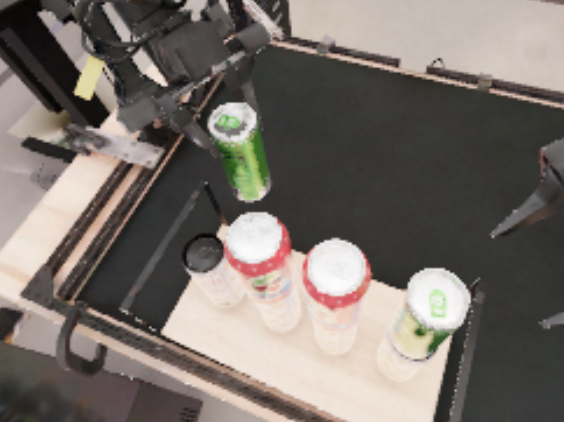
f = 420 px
Could you tell me the width of the red can at (329, 280)?
5.9 centimeters
What distance separates the red can at (329, 280) from the camera?
38.5 centimeters
how far apart the green can at (241, 157) and the white can at (397, 357)
28.3 centimeters
